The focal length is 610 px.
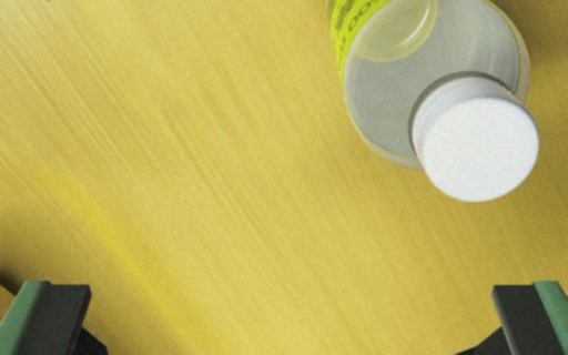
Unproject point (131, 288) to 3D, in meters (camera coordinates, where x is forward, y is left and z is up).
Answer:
(0.439, 0.109, -0.080)

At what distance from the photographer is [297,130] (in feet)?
1.260

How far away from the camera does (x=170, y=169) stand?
0.397 m

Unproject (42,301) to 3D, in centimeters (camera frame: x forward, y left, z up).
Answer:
(11.0, 4.4, -2.2)

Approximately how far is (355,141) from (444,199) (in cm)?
7.3

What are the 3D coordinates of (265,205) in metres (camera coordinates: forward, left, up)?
(0.408, 0.012, -0.019)

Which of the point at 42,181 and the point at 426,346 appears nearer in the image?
the point at 42,181

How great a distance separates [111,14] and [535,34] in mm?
246

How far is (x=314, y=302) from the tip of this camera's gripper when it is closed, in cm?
31.9

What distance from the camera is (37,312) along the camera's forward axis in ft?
0.356

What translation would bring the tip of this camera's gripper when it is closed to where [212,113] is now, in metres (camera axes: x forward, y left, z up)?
(0.249, 0.046, 0.060)

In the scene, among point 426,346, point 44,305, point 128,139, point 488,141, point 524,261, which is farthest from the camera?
point 426,346

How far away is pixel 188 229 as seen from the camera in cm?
41.7

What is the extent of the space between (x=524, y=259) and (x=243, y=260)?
0.636ft

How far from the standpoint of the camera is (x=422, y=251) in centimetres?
42.1

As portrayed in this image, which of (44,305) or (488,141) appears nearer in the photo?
(44,305)

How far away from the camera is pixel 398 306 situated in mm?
442

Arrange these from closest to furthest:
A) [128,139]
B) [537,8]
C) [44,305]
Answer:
[44,305]
[537,8]
[128,139]

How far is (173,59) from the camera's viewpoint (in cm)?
36.5

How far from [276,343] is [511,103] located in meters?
0.343

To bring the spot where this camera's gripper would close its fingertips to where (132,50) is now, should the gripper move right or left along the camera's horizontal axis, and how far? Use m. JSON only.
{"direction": "left", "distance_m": 0.091}

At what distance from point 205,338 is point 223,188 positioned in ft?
0.420

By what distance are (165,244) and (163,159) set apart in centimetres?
6.5

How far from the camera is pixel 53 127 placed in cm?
38.6

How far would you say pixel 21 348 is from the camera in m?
0.102

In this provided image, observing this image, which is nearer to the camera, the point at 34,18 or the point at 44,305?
the point at 44,305

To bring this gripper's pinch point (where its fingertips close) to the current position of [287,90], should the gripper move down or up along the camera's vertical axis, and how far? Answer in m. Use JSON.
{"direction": "up", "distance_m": 0.073}
